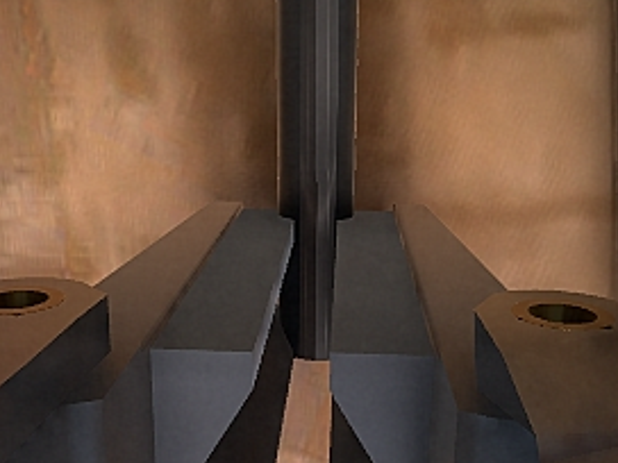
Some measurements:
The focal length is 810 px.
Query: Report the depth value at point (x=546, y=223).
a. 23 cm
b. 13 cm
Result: b.
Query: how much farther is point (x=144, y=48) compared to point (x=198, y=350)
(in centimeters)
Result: 6 cm.
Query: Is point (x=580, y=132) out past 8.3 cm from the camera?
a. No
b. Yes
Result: b.
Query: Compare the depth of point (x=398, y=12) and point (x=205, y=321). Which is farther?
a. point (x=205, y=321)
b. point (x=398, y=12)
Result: b.
